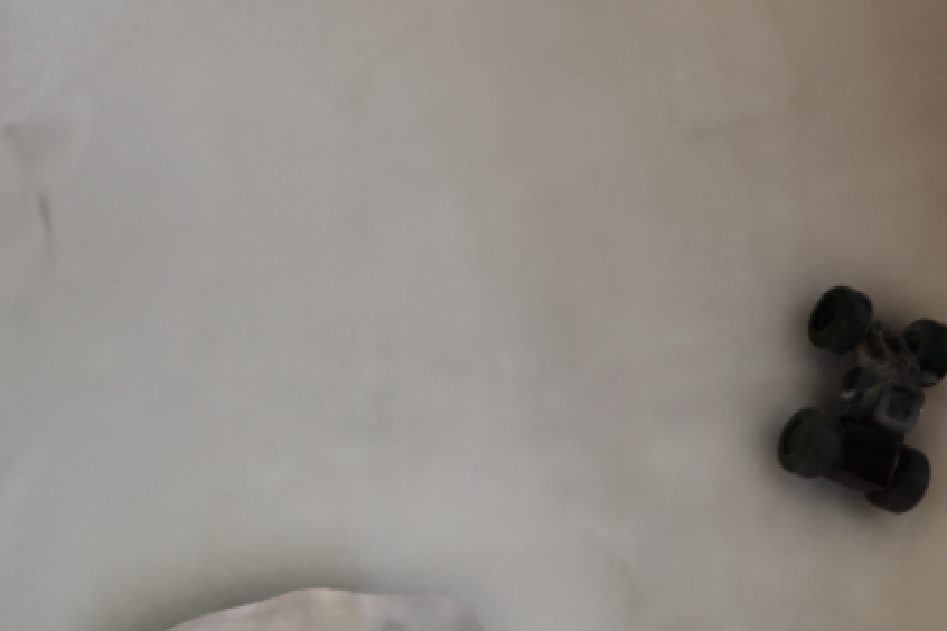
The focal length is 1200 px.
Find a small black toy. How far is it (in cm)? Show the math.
Location: (878, 383)
Edges: (847, 487), (888, 324)
Apparent size = sqrt((888 - 847)^2 + (487 - 324)^2) = 168 px
Physical size ≈ 3.3 cm
Depth = focal length * physical size / apparent size = 1200 * 3.3 / 168 = 23.6 cm
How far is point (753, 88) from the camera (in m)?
0.248
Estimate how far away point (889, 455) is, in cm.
22.4
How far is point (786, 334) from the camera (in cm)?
23.9
